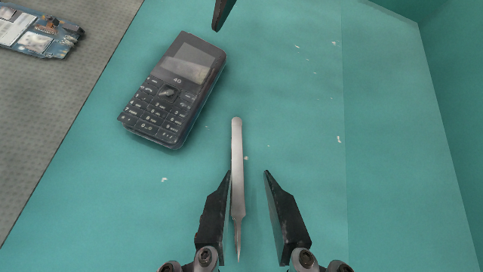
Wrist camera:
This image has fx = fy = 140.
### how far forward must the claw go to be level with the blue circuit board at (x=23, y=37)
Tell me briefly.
Something like 6.2 cm.

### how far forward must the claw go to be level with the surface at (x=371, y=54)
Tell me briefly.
Something like 18.8 cm.

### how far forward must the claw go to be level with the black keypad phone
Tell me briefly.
Something like 4.1 cm.

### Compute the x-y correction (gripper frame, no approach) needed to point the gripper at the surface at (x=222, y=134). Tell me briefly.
Go 2.6 cm left and 1.5 cm up.

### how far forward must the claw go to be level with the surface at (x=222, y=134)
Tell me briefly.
Something like 4.4 cm.

